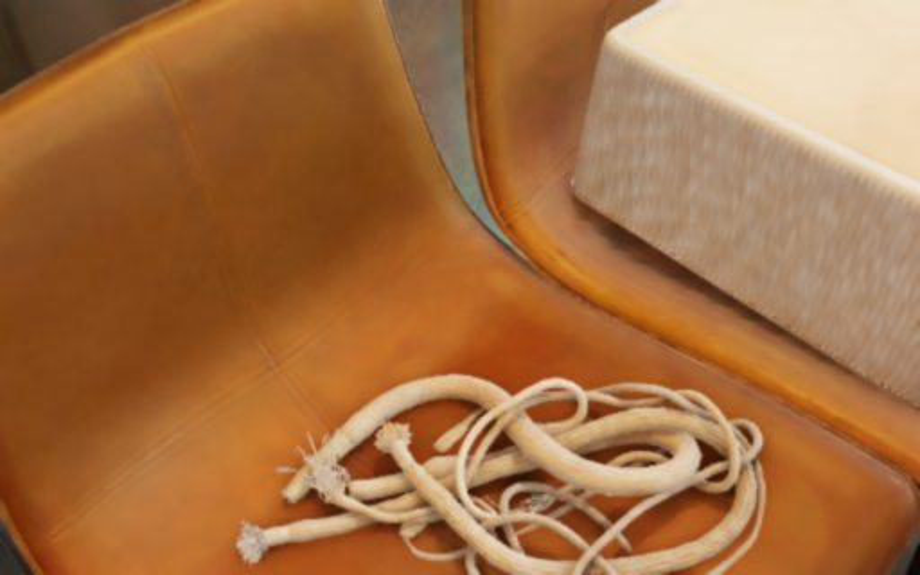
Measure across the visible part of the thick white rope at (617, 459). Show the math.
Physical size ≈ 13.0 cm
Edge pixels: (510, 447), (696, 468)
Size in the image = √((696 - 510)² + (468 - 447)²) = 187 px
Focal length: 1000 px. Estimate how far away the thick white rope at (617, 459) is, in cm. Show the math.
Depth = focal length × physical size / size in the image = 1000 × 13.0 / 187 = 69.5 cm
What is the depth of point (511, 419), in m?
0.69
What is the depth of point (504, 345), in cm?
77.7
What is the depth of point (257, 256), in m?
0.71
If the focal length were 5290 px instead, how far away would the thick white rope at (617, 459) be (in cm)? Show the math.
Depth = focal length × physical size / size in the image = 5290 × 13.0 / 187 = 367.8 cm
